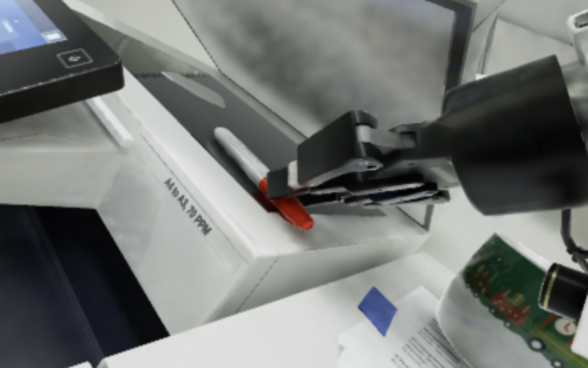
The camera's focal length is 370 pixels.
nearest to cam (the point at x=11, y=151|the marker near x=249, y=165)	point at x=11, y=151
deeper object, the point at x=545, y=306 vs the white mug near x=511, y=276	white mug near x=511, y=276
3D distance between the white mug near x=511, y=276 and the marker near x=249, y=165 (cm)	20
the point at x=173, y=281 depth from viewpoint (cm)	24
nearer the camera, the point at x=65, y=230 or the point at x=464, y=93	point at x=464, y=93
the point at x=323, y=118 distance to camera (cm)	55
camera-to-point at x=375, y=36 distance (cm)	29
